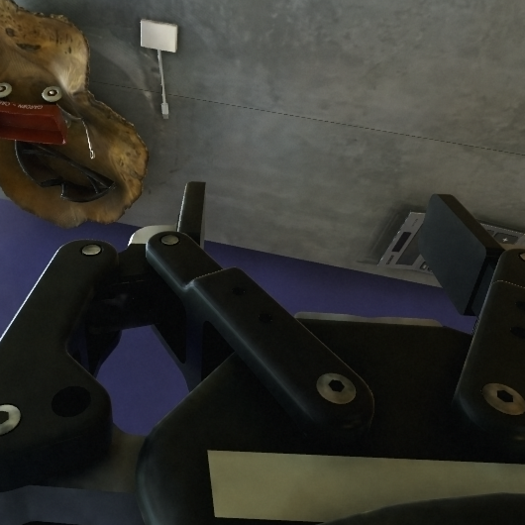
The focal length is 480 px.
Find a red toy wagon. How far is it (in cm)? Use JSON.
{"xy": [36, 119], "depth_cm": 55.2}
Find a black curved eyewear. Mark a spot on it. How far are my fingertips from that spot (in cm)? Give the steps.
Where the fingertips would meet: pixel (311, 201), depth ≈ 17.0 cm
Black curved eyewear: pixel (36, 171), depth ≈ 60.6 cm
Ahead = object depth − fingertip depth = 60.6 − 17.0 = 43.6 cm
Right of the fingertips ≈ -25.6 cm
Down from the fingertips ≈ -4.8 cm
Straight-line distance = √(ahead² + right² + down²) = √(43.6² + (-25.6)² + (-4.8)²) = 50.8 cm
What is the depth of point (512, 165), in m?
0.506
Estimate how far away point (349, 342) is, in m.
0.092
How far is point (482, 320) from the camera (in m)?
0.089
